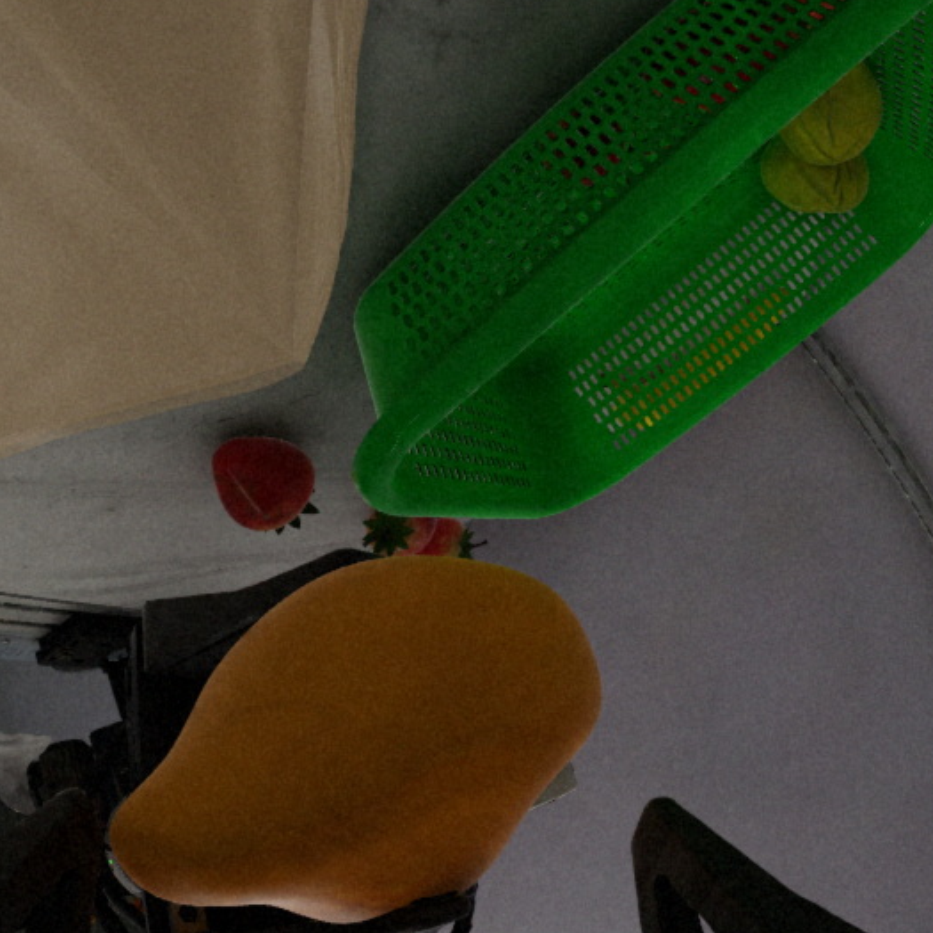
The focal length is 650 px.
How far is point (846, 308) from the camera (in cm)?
56.1
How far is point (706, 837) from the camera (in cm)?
7.4
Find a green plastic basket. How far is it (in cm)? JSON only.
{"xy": [493, 358], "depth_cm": 22.4}
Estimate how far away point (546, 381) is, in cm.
46.3
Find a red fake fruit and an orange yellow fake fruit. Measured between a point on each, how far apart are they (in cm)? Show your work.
Red fake fruit: pixel (269, 482), depth: about 37.6 cm
Orange yellow fake fruit: pixel (297, 734), depth: about 8.0 cm
Gap in the image plane: about 6.6 cm
Depth gap = 37.6 - 8.0 = 29.6 cm
Straight-line distance = sqrt(gap in the image plane^2 + depth gap^2) = sqrt(6.6^2 + 29.6^2) = 30.3 cm
